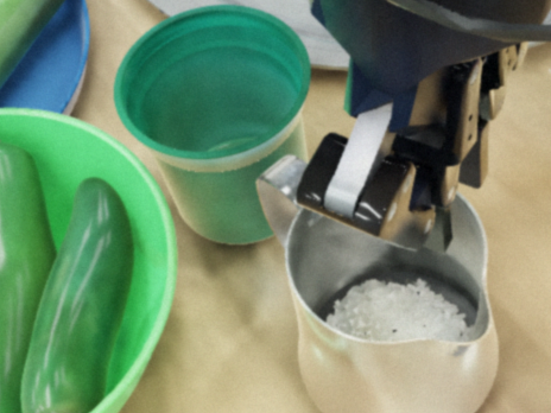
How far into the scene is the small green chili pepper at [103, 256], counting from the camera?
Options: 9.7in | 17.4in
17.4in
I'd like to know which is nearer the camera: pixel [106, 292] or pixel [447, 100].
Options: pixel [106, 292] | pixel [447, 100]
pixel [447, 100]
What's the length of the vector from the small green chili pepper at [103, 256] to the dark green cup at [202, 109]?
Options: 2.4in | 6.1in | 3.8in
3.8in
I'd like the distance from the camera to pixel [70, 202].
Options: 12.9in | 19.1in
19.1in
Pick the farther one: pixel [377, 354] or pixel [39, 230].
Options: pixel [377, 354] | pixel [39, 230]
pixel [39, 230]
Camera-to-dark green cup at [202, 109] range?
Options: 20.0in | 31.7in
20.0in
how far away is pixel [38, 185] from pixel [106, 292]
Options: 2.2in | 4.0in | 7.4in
2.2in
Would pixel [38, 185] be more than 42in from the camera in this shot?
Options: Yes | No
No
